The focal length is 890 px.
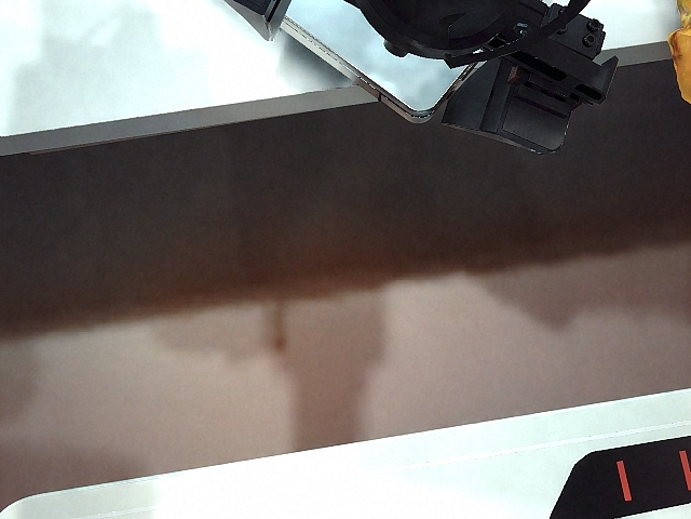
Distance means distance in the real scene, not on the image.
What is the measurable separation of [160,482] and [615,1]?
0.335m

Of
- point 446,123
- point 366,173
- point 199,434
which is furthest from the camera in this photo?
point 366,173

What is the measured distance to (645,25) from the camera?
0.467 m

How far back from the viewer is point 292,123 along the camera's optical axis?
1255 millimetres

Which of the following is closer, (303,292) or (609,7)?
(609,7)

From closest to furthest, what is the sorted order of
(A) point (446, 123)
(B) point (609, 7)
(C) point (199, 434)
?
(A) point (446, 123) < (B) point (609, 7) < (C) point (199, 434)

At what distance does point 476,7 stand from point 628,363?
96.2cm

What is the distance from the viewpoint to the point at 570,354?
1178 millimetres

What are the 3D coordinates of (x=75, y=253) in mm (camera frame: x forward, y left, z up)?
(1214, 367, 8)

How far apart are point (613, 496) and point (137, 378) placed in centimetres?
85.9

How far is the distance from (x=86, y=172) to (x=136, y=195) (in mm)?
78

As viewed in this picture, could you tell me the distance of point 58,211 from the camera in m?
1.227

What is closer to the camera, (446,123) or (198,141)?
(446,123)

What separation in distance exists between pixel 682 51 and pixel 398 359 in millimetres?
772

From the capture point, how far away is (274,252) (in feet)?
3.978

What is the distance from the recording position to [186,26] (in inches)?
18.43

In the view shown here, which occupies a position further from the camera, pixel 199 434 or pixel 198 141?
pixel 198 141

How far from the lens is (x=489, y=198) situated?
1.228 m

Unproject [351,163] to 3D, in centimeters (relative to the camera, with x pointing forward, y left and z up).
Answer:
(124.1, -0.8, 13.3)

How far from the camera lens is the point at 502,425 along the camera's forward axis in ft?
1.385

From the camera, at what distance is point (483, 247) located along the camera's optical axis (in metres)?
1.213

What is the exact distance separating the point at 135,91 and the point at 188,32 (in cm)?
4.2

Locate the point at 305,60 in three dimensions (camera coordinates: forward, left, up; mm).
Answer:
(463, 21, 103)
